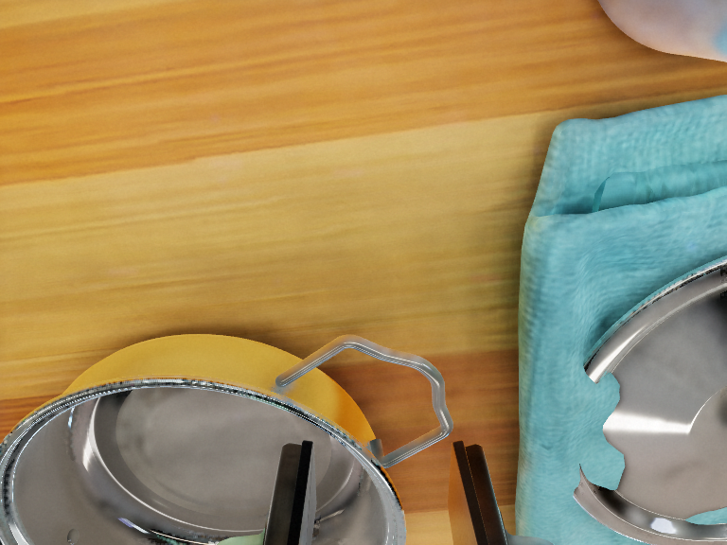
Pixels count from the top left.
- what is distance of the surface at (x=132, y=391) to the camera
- It's roughly 0.163 meters from the lens.
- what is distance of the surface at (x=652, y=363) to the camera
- It's roughly 0.141 meters from the lens.
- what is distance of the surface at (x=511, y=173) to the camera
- It's roughly 0.133 meters from the lens.
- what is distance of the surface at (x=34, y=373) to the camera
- It's roughly 0.162 meters from the lens.
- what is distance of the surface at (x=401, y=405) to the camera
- It's roughly 0.167 meters from the lens.
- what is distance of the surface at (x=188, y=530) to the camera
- It's roughly 0.189 meters from the lens.
